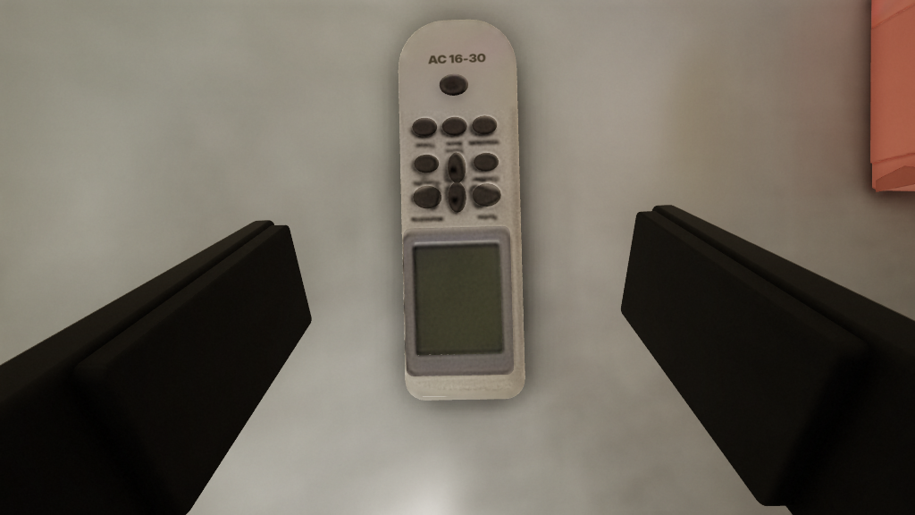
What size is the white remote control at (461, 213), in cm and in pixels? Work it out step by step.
True span: about 13.0 cm
Opposite edges: (457, 19), (465, 399)
Apparent span = sqrt((465 - 457)^2 + (399 - 19)^2) = 380 px
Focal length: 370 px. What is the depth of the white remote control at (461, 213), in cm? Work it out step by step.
Distance = focal length * true span / apparent span = 370 * 13.0 / 380 = 12.7 cm
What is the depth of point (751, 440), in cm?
4.2
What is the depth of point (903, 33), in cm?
13.2
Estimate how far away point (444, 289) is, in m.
0.125
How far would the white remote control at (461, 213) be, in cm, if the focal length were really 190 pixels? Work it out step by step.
Distance = focal length * true span / apparent span = 190 * 13.0 / 380 = 6.5 cm
